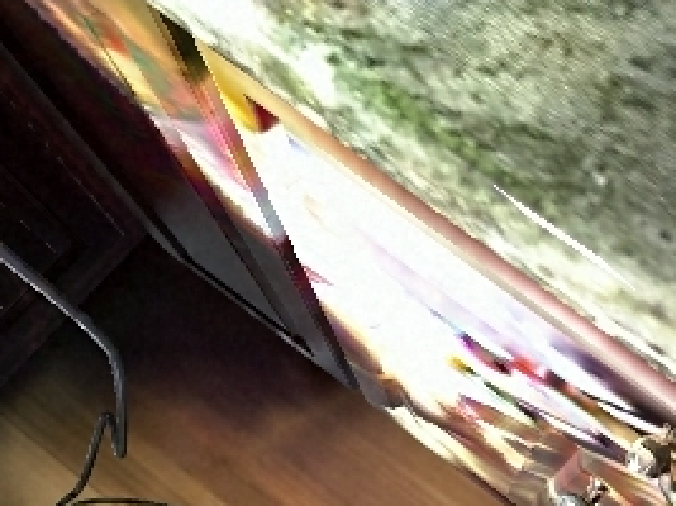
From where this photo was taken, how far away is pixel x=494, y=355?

45.1 cm.

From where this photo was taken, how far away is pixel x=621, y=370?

33.2 cm.

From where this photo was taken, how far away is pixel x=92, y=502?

113.3 cm.

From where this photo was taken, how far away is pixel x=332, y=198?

41.7 cm.

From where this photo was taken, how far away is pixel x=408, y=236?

38.2 cm.

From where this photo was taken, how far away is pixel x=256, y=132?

41.1 cm.

